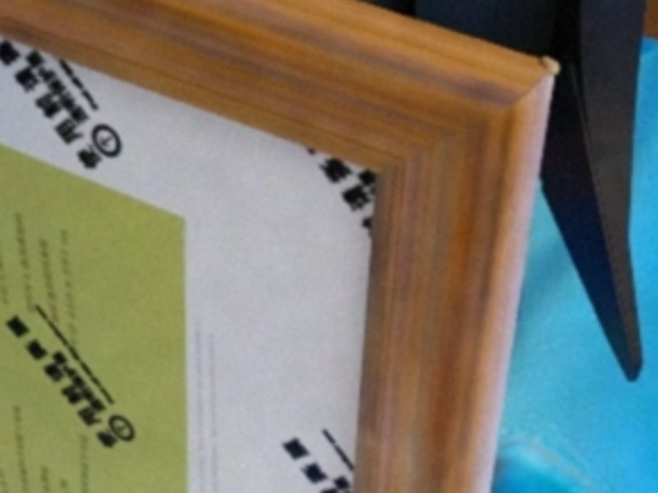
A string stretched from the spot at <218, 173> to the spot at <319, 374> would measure 50 millimeters.
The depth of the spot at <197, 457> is 364 millimeters.
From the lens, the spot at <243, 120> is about 295 millimeters away.
